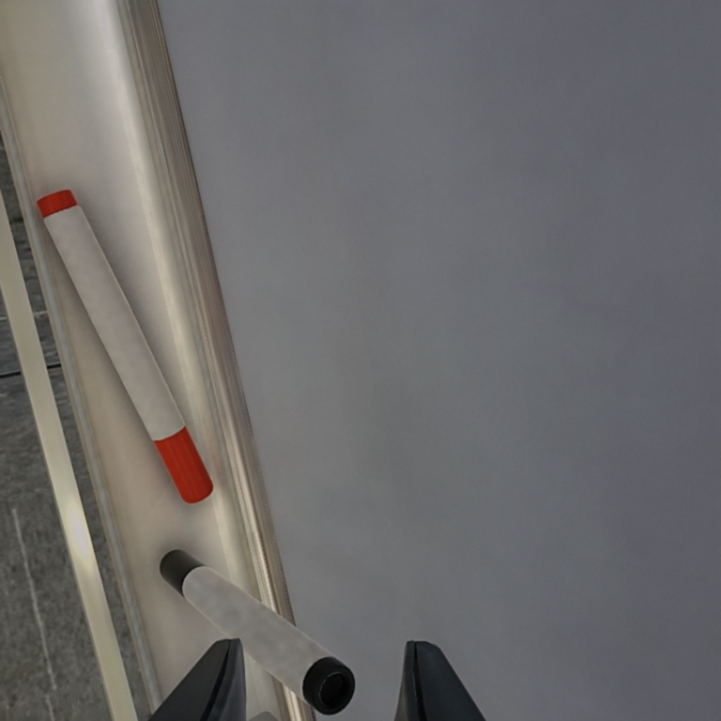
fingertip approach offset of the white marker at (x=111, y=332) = 0.12 m
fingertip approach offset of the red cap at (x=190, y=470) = 0.12 m
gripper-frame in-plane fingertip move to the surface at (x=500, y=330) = 0.03 m right / 0.03 m up
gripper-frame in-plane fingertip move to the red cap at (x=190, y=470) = 0.05 m left / 0.04 m down
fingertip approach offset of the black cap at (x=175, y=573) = 0.10 m
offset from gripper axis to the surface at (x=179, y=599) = 0.05 m left / 0.08 m down
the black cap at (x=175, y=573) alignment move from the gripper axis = 0.05 m left / 0.06 m down
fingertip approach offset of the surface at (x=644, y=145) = 0.02 m
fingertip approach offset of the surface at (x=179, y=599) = 0.11 m
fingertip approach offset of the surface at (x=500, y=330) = 0.04 m
